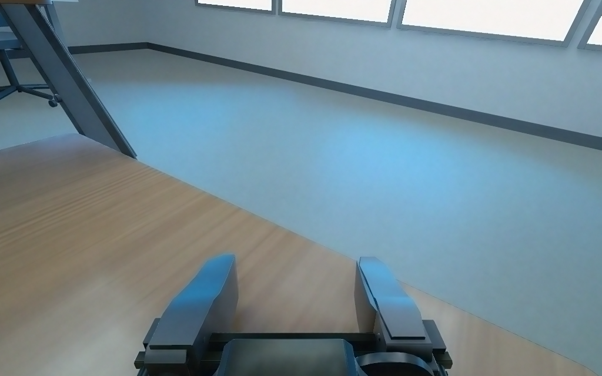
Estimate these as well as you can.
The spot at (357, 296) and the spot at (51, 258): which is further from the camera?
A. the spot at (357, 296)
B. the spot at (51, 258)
B
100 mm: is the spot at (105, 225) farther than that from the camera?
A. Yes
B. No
A
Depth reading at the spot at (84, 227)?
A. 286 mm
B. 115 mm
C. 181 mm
C
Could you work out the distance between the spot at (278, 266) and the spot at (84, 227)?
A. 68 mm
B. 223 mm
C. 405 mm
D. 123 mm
D
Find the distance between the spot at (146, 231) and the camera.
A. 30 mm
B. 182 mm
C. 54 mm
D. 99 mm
B
